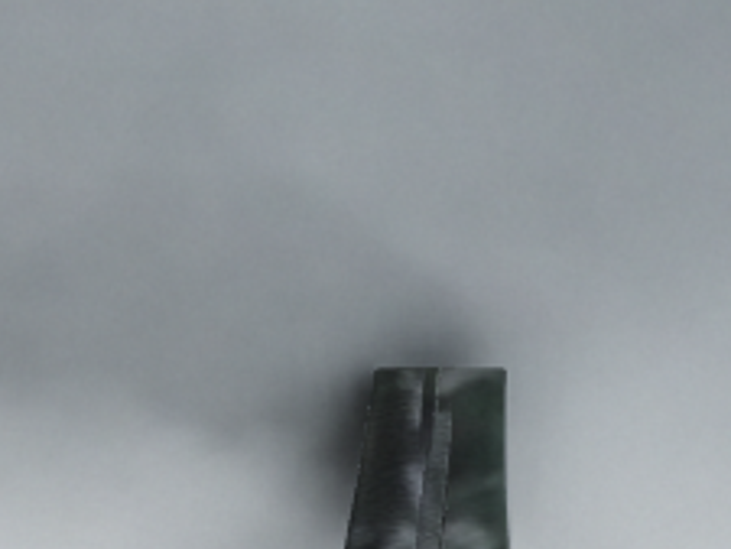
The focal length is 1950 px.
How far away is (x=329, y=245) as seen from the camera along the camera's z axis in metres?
0.161

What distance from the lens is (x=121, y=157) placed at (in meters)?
0.153

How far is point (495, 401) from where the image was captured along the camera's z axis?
0.521ft

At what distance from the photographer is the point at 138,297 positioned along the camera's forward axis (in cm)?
15.9

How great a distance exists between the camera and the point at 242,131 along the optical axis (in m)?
0.155

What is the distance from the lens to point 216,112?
154mm

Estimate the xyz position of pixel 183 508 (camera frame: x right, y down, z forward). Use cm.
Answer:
(-1.5, 2.0, 16.9)

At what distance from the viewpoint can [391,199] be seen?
16.1cm

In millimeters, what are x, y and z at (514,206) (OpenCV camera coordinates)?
(13, -6, 164)

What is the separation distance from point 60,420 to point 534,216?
43 millimetres

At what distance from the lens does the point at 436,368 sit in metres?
0.164

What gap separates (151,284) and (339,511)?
0.094ft

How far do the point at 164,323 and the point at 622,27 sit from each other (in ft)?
0.147

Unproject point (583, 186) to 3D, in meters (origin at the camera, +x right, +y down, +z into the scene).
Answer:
(0.018, -0.007, 0.165)

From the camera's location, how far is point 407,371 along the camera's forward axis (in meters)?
0.165

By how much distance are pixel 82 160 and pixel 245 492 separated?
0.112 feet
